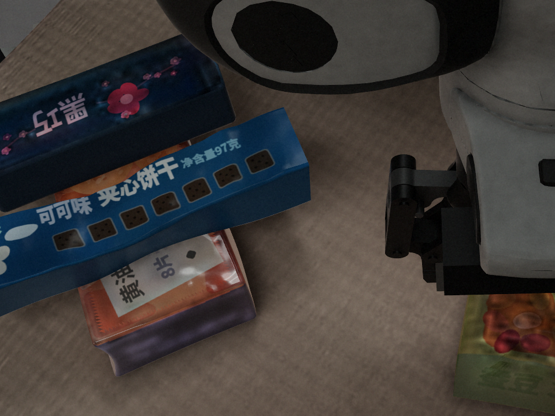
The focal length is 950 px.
estimated depth of the dark blue box at (49,151) = 57.5 cm
proximity winner point (551,170) vs the blue snack package at (80,241) = point (551,170)
greater camera distance (point (458,178), point (198,178)) = point (198,178)
estimated depth of the orange snack box at (210,285) = 55.4 cm
3D distance between the orange snack box at (210,285) and the dark blue box at (49,151) = 12.8 cm
viewer distance to point (205,129) = 60.7 cm
